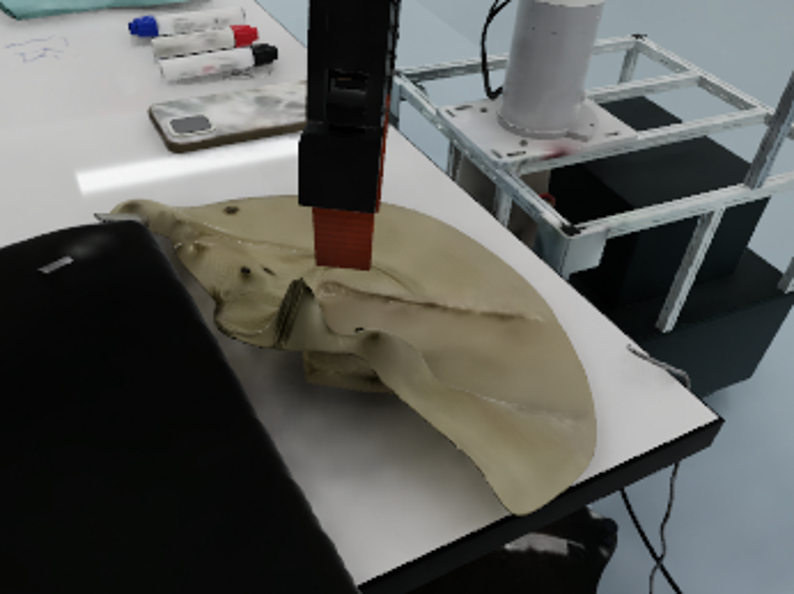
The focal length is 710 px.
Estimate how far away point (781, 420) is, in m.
1.473
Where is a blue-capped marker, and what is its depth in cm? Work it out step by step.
Location: (164, 24)
Endpoints: (128, 29), (245, 14)
Size in the image = √((245 - 128)² + (29 - 14)²) = 118 px
True size ≈ 12.6 cm
Distance = focal length · true size / size in the image = 710 · 12.6 / 118 = 75.8 cm
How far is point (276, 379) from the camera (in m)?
0.422
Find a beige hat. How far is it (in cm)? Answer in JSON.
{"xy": [496, 388], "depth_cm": 41.7}
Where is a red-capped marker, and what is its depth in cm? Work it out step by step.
Location: (164, 47)
Endpoints: (151, 47), (259, 33)
Size in the image = √((259 - 151)² + (47 - 33)²) = 109 px
True size ≈ 11.2 cm
Distance = focal length · true size / size in the image = 710 · 11.2 / 109 = 73.0 cm
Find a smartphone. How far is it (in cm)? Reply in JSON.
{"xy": [191, 127], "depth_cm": 60.2}
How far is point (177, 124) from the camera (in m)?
0.604
